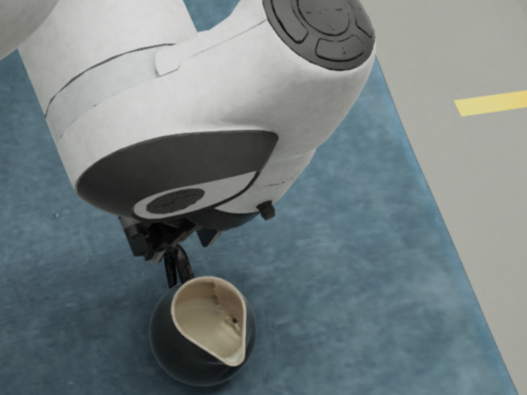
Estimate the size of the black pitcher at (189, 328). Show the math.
True size: about 8.8 cm
Opposite edges: (161, 366), (226, 280)
Apparent size = sqrt((226 - 161)^2 + (366 - 280)^2) = 108 px
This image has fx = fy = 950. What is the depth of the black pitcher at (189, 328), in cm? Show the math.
Depth = focal length * true size / apparent size = 950 * 8.8 / 108 = 77.4 cm
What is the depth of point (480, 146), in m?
1.951
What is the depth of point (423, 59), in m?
2.038
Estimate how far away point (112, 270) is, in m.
0.846
